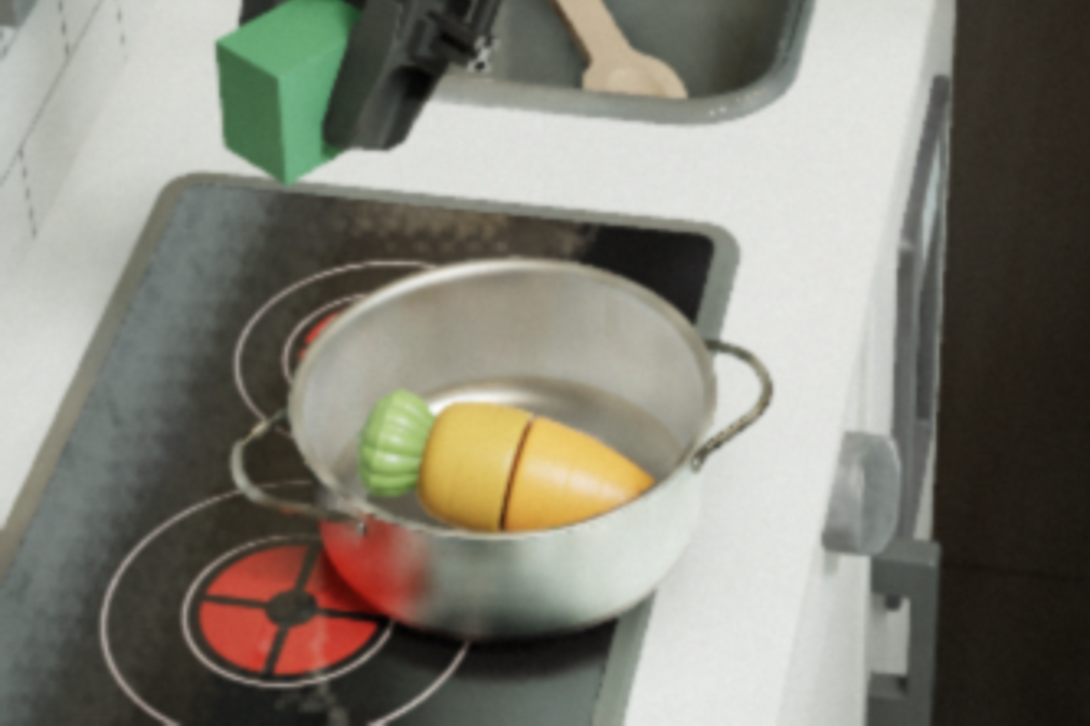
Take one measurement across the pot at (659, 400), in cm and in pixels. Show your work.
Real size ≈ 12.6 cm
Edge pixels: (320, 330), (683, 555)
Apparent size = √((683 − 320)² + (555 − 330)²) = 427 px
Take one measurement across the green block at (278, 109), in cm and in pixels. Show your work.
Real size ≈ 4.9 cm
Edge pixels: (271, 176), (292, 0)
Apparent size = √((292 − 271)² + (176 − 0)²) = 177 px
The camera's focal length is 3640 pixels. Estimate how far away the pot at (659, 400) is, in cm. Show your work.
Depth = focal length × real size / apparent size = 3640 × 12.6 / 427 = 107.4 cm
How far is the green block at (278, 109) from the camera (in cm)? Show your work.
Depth = focal length × real size / apparent size = 3640 × 4.9 / 177 = 100.8 cm
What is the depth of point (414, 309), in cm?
108.3
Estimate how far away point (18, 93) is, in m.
1.149
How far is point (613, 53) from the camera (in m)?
1.347
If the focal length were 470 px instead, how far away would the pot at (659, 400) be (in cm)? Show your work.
Depth = focal length × real size / apparent size = 470 × 12.6 / 427 = 13.9 cm
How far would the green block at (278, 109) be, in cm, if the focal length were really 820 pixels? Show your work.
Depth = focal length × real size / apparent size = 820 × 4.9 / 177 = 22.7 cm
